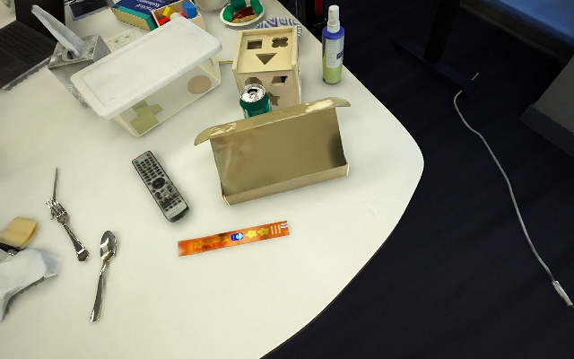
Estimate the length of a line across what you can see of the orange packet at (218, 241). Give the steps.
Real span ≈ 21.9 cm
Edges: (178, 249), (287, 228)
Span in the image = √((287 − 178)² + (249 − 228)²) = 111 px
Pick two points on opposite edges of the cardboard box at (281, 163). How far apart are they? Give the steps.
Real span ≈ 16.6 cm
Edges: (269, 112), (288, 191)
Span in the image = √((288 − 269)² + (191 − 112)²) = 81 px
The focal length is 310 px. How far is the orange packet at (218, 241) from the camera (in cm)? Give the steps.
Distance = focal length × real span ÷ span in the image = 310 × 21.9 ÷ 111 = 61.2 cm
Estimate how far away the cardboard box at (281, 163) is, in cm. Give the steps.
Distance = focal length × real span ÷ span in the image = 310 × 16.6 ÷ 81 = 63.5 cm
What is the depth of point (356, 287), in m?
1.245
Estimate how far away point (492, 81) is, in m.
1.754
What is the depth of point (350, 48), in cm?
204.3
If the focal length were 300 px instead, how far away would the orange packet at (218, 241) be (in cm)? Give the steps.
Distance = focal length × real span ÷ span in the image = 300 × 21.9 ÷ 111 = 59.2 cm
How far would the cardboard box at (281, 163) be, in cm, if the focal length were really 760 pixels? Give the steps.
Distance = focal length × real span ÷ span in the image = 760 × 16.6 ÷ 81 = 155.8 cm
